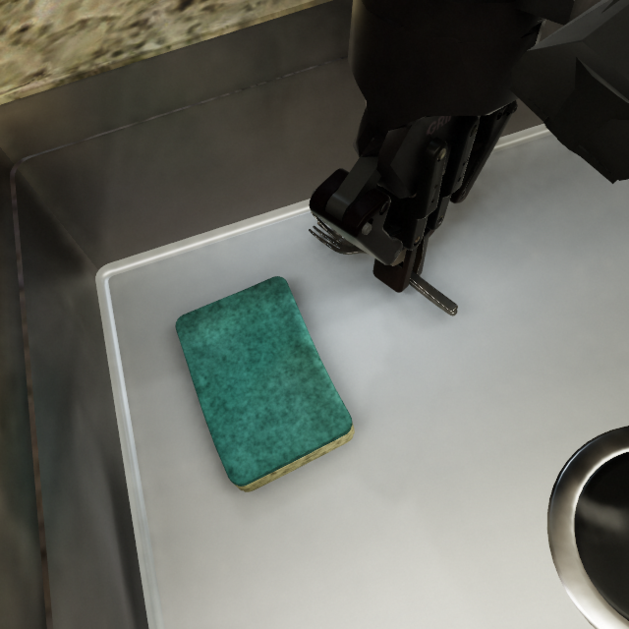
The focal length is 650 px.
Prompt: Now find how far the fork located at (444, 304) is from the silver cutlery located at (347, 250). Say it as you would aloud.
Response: sixty-six millimetres

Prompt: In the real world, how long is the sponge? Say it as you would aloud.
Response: one hundred nine millimetres

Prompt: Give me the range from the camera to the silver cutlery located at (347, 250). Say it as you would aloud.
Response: three hundred eighty millimetres

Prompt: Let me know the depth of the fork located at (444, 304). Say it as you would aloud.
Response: three hundred fifty-three millimetres

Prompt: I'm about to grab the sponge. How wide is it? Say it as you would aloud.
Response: sixty-nine millimetres

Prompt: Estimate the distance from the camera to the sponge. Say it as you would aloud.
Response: three hundred forty-nine millimetres

